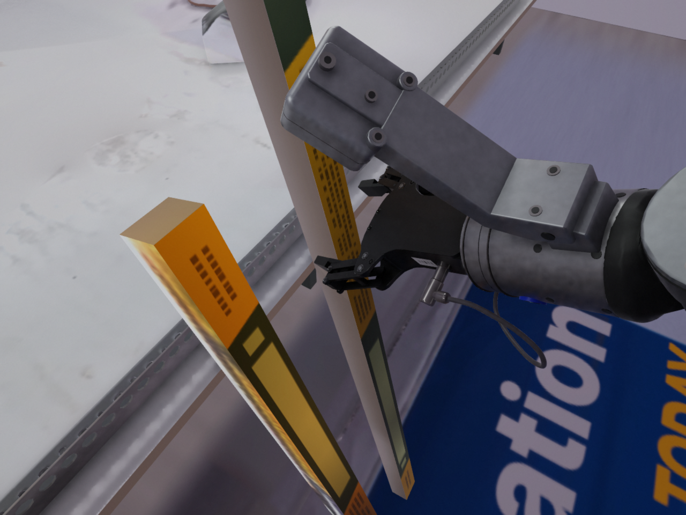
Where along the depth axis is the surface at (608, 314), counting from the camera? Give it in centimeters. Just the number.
18.2
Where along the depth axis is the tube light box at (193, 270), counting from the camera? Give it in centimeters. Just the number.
31.7
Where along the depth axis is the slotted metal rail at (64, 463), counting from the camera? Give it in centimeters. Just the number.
36.2
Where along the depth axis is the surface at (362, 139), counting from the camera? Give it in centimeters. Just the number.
16.8
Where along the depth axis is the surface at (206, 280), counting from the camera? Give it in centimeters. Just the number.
32.9
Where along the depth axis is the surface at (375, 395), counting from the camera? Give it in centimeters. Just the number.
69.6
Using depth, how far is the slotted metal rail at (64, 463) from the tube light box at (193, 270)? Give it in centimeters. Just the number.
21.8
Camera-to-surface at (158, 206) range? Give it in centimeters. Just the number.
32.8
